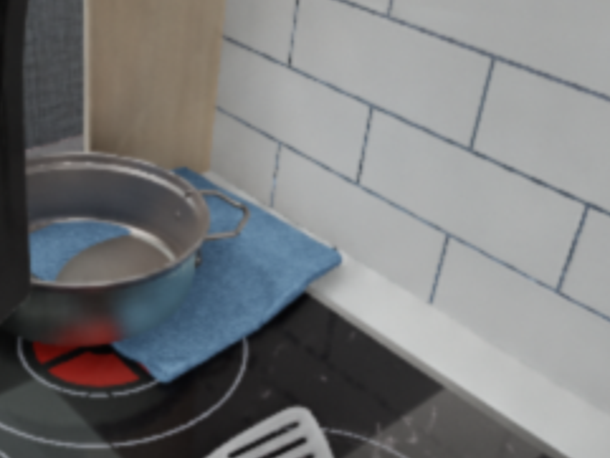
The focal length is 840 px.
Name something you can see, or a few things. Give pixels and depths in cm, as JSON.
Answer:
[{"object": "metal pot", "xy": [89, 294], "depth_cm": 28.2}]

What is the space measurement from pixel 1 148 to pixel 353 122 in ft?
0.75

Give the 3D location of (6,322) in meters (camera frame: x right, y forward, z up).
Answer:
(-0.106, 0.292, -0.033)

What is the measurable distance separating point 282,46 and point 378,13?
0.191 feet

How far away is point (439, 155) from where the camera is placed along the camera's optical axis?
0.34m

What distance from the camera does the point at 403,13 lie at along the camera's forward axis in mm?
332

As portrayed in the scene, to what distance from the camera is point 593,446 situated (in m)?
0.30

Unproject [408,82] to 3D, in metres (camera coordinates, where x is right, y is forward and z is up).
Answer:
(0.041, 0.340, 0.059)

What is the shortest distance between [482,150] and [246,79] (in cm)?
13.1

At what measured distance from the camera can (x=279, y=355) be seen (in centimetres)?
31.6

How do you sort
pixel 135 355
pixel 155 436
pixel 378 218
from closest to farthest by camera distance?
pixel 155 436, pixel 135 355, pixel 378 218

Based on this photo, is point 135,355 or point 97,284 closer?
point 97,284

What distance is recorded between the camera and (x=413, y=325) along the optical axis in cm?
35.1

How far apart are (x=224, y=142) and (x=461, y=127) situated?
145mm

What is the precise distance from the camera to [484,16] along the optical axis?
1.010 ft

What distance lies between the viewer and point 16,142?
0.493 ft

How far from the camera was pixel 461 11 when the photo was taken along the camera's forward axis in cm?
31.4

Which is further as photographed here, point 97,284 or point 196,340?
point 196,340
